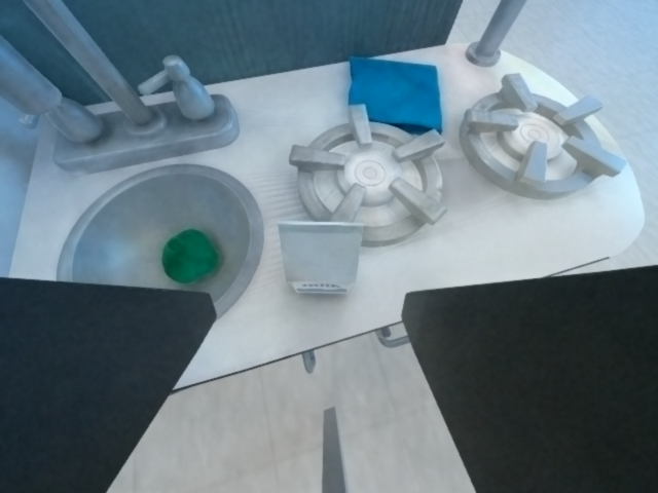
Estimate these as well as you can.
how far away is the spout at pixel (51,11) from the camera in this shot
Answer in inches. ~5 in.
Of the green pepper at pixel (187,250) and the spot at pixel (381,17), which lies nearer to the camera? The green pepper at pixel (187,250).
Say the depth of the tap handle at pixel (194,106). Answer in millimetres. ~200 mm.
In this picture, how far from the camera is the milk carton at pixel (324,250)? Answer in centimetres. ~11 cm.
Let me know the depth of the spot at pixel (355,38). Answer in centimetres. ~26 cm.
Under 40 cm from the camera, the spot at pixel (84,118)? Yes.
